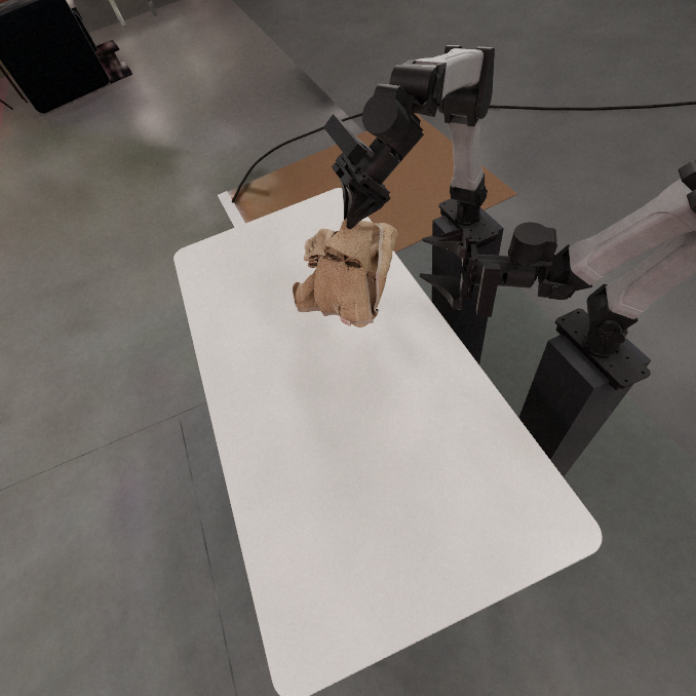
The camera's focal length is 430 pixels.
Q: Say which is more distant from the camera: the brown towel at (356, 255) or point (443, 219).
1: the brown towel at (356, 255) 2: point (443, 219)
A: 2: point (443, 219)
Q: Point (307, 317) nearer to the lens than point (308, 248)?
1: Yes 2: No
A: 2: No
Q: Is point (210, 351) in front of point (399, 238), as seen from the camera?
1: No 2: Yes
A: 2: Yes
